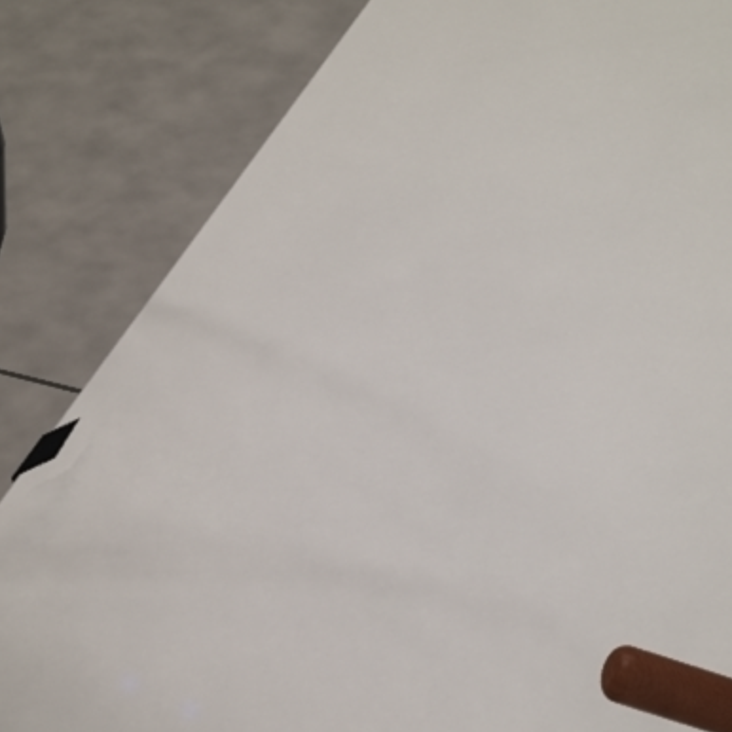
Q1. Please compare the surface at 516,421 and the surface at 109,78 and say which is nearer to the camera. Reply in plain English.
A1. The surface at 516,421 is closest.

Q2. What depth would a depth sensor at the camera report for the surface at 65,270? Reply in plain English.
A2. The camera is 74.4 inches from the surface at 65,270.

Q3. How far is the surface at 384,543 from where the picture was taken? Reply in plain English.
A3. About 34.7 inches from the camera.

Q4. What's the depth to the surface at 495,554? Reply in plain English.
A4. 34.5 inches, roughly.

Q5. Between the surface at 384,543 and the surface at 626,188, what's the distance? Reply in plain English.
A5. It comes to 6.1 inches.

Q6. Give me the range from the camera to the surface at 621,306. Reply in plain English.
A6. Maybe 37.3 inches.

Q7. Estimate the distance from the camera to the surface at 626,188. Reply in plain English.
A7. The depth is 38.8 inches.

